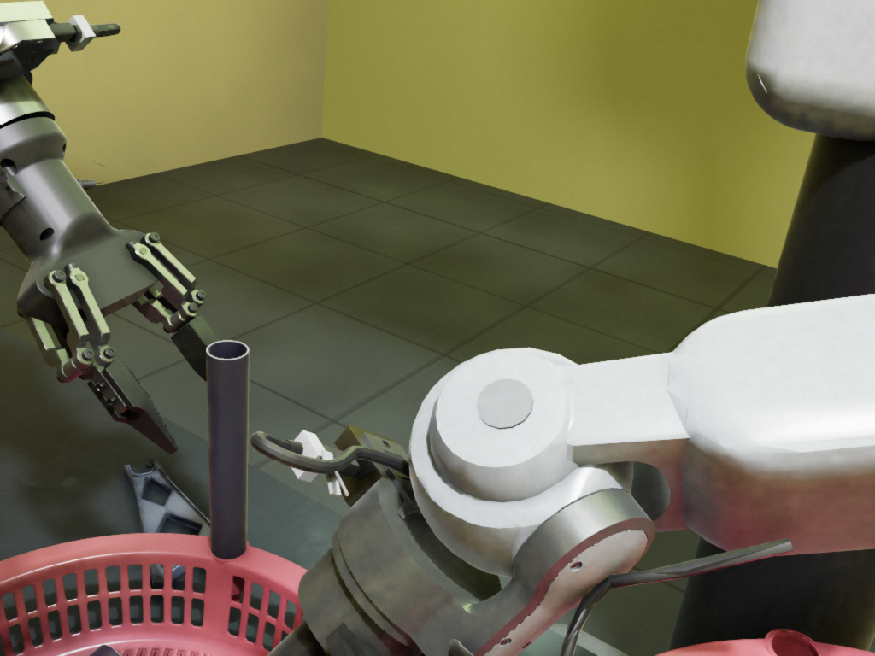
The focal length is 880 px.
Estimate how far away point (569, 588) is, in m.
0.334
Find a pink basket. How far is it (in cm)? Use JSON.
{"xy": [198, 553], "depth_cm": 55.4}
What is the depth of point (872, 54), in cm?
43.4
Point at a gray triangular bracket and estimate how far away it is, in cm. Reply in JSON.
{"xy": [192, 516], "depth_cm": 68.0}
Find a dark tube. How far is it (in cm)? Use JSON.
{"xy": [227, 530], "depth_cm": 54.1}
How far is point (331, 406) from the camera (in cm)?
203.9
